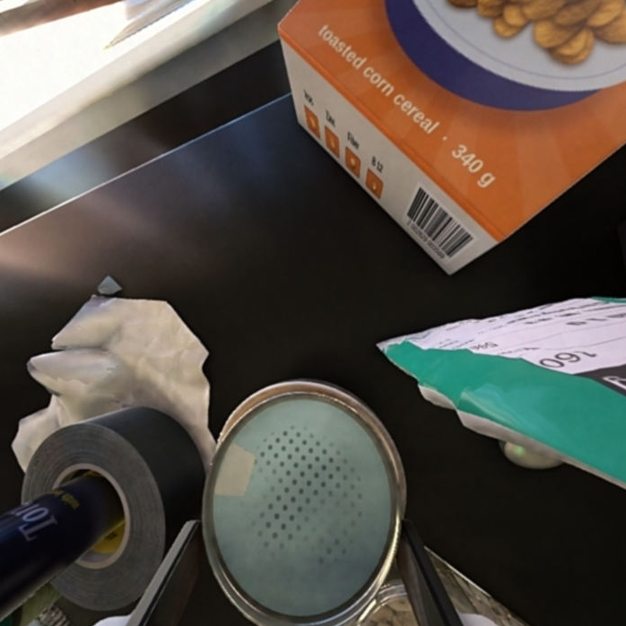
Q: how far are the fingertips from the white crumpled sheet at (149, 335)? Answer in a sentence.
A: The gap between the jaw tips and the white crumpled sheet is about 0.225 m.
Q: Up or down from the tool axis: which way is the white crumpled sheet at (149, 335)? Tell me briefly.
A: Shift up.
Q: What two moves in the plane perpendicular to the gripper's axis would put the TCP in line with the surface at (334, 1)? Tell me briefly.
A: Move 0.021 m right and 0.294 m up.
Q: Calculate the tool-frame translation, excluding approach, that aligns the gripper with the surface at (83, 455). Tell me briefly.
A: It's 0.187 m left and 0.019 m down.
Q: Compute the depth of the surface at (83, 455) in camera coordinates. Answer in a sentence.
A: The camera sees the surface at (83, 455) at a depth of 0.169 m.
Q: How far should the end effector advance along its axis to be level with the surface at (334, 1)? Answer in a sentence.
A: Projected onto the approach axis, the distance from the fingertips to the surface at (334, 1) comes to 0.061 m.
